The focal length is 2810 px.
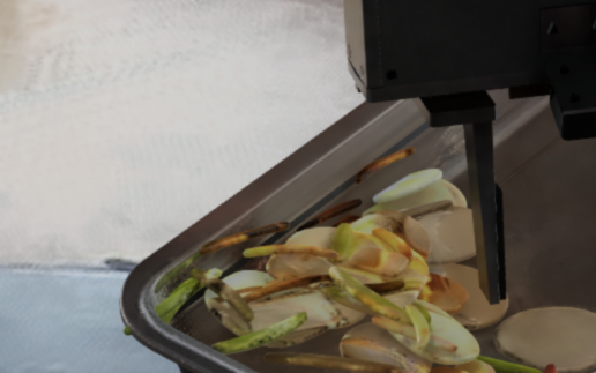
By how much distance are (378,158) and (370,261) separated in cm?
7.3

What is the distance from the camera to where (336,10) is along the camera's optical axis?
294.8cm

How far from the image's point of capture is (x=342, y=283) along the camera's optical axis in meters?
1.146

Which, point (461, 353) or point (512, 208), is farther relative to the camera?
point (512, 208)

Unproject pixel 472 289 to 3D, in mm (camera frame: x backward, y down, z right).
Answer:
(-1191, 44, 74)

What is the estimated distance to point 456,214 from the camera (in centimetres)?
122.8

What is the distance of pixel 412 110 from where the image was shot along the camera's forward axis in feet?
4.088

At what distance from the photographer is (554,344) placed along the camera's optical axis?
3.828 feet

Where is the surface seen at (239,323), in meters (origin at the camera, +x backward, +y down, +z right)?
(-1.138, 0.056, -0.024)

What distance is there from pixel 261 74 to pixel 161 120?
0.417 feet

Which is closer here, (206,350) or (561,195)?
(206,350)

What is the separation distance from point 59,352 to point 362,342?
138.2 cm

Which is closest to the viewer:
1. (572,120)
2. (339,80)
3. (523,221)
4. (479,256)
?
(572,120)

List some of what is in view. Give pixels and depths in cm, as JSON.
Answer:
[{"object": "pale vegetable slice", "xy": [400, 347], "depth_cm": 114.0}]

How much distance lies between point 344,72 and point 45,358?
0.525 meters

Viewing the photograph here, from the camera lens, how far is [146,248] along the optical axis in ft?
8.607

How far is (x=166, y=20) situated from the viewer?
2936 mm

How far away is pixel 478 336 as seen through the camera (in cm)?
117.6
